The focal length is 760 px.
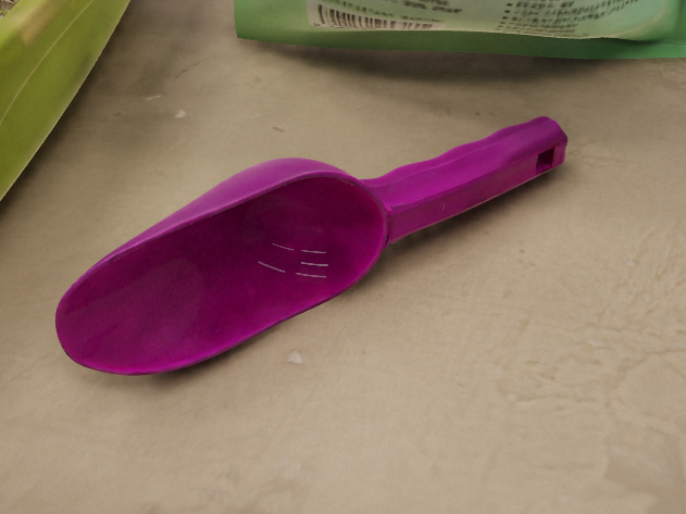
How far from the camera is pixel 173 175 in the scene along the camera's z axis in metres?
0.350

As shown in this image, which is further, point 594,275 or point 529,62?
point 529,62

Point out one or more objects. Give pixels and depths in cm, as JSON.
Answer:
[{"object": "purple scoop", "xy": [315, 251], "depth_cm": 30.9}]

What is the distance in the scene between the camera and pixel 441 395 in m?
0.267

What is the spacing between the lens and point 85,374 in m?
0.271

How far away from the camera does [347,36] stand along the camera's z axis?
41.6 cm

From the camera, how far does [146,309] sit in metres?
0.266

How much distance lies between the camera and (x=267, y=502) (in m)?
0.238

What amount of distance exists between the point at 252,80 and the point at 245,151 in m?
0.061

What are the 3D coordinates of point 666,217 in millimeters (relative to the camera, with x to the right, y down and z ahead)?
(142, -17, 334)

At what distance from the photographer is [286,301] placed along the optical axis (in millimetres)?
295

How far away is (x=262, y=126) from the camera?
1.239 ft

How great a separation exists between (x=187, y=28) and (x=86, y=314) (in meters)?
0.252

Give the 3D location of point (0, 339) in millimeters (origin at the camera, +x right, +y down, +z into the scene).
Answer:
(-127, 31, 282)

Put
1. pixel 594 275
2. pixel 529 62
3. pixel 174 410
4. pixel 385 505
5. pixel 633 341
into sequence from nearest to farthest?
pixel 385 505 → pixel 174 410 → pixel 633 341 → pixel 594 275 → pixel 529 62

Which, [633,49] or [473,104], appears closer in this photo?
[473,104]

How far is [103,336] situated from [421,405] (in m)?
0.110

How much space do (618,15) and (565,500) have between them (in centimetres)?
24.7
